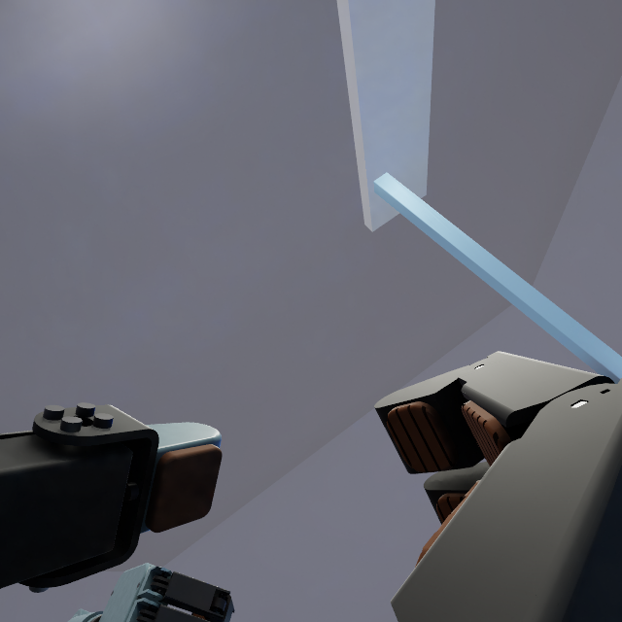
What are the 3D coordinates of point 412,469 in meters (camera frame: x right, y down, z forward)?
(0.026, 0.041, 0.132)

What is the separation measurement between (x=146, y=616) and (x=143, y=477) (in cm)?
36.8

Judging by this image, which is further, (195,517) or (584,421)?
(195,517)

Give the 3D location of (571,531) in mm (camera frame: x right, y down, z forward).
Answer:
(24, 20, 47)

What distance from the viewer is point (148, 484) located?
115 millimetres

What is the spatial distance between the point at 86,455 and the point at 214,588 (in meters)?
0.39

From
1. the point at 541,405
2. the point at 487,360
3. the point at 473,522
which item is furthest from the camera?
the point at 487,360

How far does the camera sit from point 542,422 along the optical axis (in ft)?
0.24

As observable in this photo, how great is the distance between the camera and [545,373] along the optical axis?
9.2cm

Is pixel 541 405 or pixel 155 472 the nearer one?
pixel 541 405

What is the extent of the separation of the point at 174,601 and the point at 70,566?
0.36 meters

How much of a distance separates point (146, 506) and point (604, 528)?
0.319 ft

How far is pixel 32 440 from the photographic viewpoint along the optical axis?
0.10m

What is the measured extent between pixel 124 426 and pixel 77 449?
0.034ft

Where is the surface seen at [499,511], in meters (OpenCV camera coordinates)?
(0.021, 0.022, 0.056)

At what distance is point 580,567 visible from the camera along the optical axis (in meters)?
0.04

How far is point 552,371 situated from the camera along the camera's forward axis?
0.299 ft

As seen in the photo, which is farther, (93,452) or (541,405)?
(93,452)

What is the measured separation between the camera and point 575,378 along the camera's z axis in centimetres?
8.3

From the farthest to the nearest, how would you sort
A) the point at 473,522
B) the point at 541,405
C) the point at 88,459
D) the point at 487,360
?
the point at 487,360 → the point at 88,459 → the point at 541,405 → the point at 473,522

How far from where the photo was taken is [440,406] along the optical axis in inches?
4.70

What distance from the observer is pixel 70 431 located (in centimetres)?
10.0
